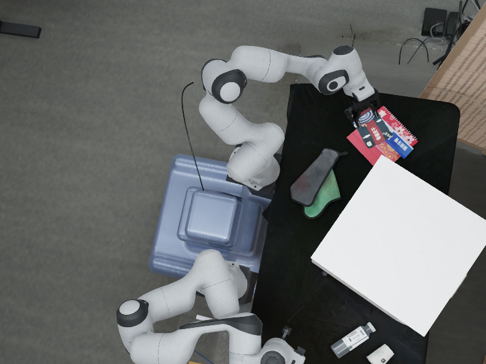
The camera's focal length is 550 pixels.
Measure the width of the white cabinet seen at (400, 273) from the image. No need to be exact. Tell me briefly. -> Around 0.4 m across.
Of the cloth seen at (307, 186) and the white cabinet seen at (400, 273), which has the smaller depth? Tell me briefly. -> That would be the white cabinet.
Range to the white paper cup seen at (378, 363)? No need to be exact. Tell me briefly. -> Depth: 2.1 m.
